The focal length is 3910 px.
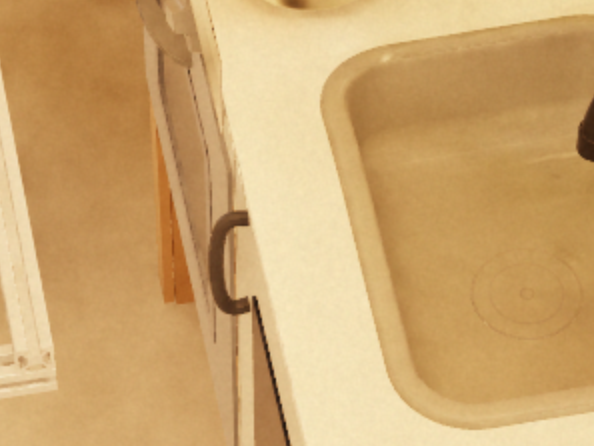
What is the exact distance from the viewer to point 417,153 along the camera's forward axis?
6.914 feet

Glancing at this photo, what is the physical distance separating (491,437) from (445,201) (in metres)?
0.20

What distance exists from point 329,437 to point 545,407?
10.8 centimetres

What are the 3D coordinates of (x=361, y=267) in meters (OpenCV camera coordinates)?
(0.032, 0.022, 1.988)

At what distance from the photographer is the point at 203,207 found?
2369mm

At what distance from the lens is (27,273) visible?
199.6 centimetres

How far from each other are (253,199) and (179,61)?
0.26m

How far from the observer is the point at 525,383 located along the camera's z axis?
6.643ft

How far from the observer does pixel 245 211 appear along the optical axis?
211.7 centimetres

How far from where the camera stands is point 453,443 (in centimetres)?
192.6

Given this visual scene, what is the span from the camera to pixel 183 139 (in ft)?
7.98

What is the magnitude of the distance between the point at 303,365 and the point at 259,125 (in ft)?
0.50

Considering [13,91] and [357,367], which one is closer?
[357,367]

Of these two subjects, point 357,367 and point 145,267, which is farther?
point 145,267

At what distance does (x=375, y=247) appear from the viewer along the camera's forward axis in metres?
1.99

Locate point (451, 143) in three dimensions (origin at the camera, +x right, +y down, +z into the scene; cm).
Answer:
(8.3, -4.3, 211.0)

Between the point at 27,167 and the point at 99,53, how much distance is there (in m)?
0.12

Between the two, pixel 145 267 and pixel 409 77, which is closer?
pixel 409 77

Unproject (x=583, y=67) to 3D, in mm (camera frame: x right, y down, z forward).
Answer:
(153, -83, 2094)

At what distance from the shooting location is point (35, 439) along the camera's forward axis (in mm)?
2739

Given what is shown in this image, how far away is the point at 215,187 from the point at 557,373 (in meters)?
0.30
